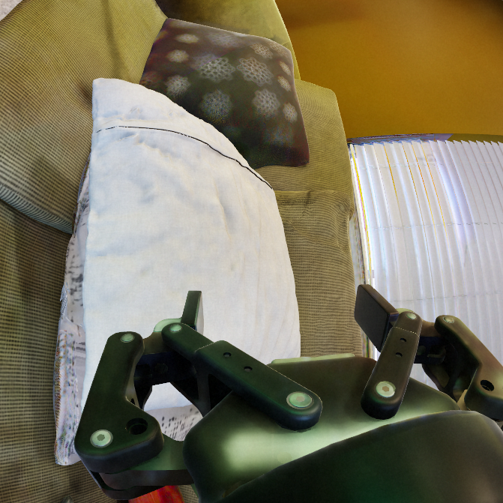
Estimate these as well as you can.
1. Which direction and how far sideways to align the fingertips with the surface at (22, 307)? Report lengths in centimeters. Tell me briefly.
30.6 centimeters to the left.
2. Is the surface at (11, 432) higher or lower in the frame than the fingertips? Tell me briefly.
In the frame, the surface at (11, 432) appears lower than the fingertips.
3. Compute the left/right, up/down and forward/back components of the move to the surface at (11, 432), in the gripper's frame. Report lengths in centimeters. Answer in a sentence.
Shift 31.1 centimeters to the left, 22.0 centimeters down and 3.1 centimeters forward.
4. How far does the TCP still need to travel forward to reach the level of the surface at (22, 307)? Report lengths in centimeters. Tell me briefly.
Approx. 14.6 centimeters.
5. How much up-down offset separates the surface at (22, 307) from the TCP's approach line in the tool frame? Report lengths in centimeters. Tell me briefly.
Shift 9.3 centimeters down to line up.
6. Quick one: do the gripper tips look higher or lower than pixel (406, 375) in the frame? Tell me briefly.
The gripper tips are higher in the frame.
